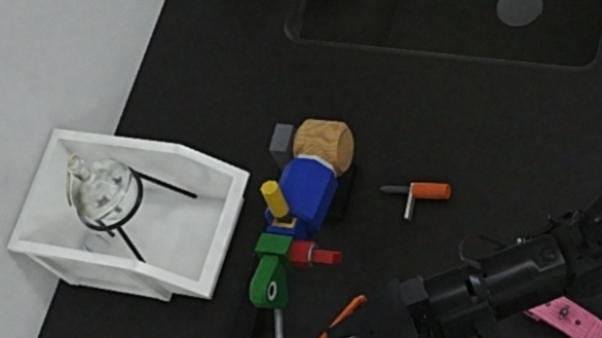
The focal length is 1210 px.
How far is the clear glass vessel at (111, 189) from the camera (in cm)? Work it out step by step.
Actual size ~ 6.7 cm
Endpoints: (72, 189), (135, 189)
Apparent size = 135 - 72 = 63 px
Depth = focal length * actual size / apparent size = 1210 * 6.7 / 63 = 128.7 cm
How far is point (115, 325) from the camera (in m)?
1.424
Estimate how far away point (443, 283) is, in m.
1.029
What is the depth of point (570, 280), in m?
1.038
